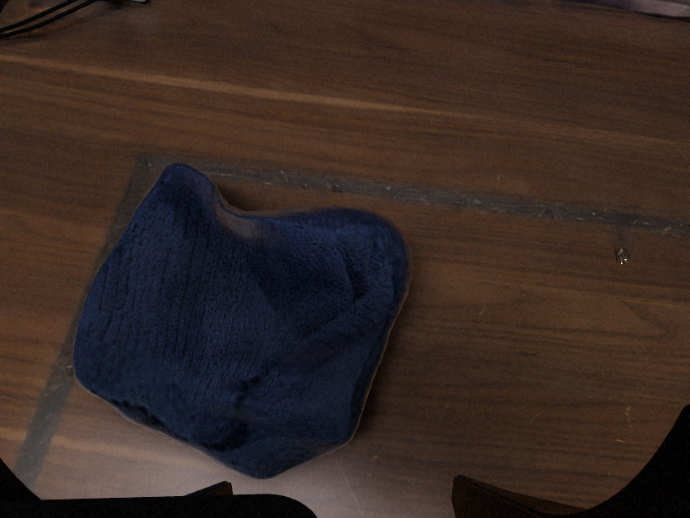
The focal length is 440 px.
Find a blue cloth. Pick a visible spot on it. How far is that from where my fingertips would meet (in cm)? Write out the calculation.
Where the fingertips would meet: pixel (343, 489), depth ≈ 14.8 cm
Blue cloth: pixel (293, 286), depth ≈ 31.2 cm
Ahead = object depth - fingertip depth = 31.2 - 14.8 = 16.4 cm
Right of the fingertips ≈ -3.9 cm
Down from the fingertips ≈ -5.5 cm
Straight-line distance = √(ahead² + right² + down²) = √(16.4² + (-3.9)² + (-5.5)²) = 17.7 cm
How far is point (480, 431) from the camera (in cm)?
33.5
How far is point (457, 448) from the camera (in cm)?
33.0
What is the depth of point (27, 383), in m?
0.340
